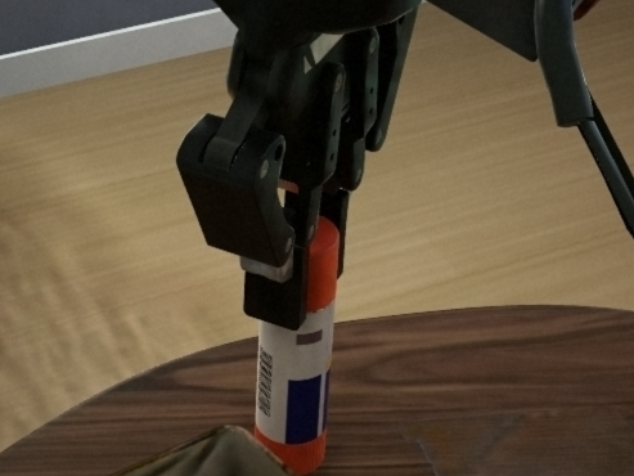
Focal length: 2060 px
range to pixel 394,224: 2.72 meters
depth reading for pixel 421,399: 0.83 meters
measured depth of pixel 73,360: 2.46 meters
